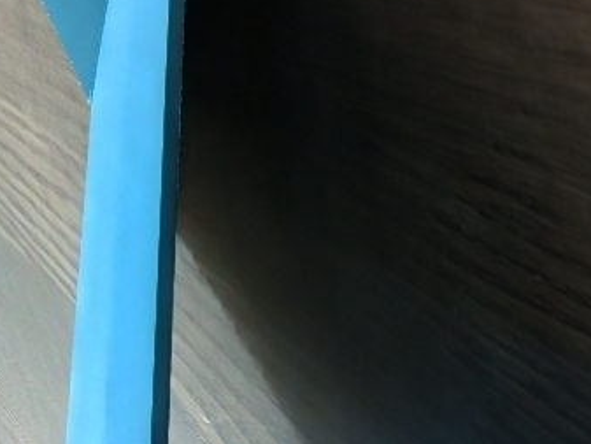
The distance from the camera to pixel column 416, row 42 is 20.8 cm.
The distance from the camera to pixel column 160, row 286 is 15.4 cm.
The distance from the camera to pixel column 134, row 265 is 18.5 cm.
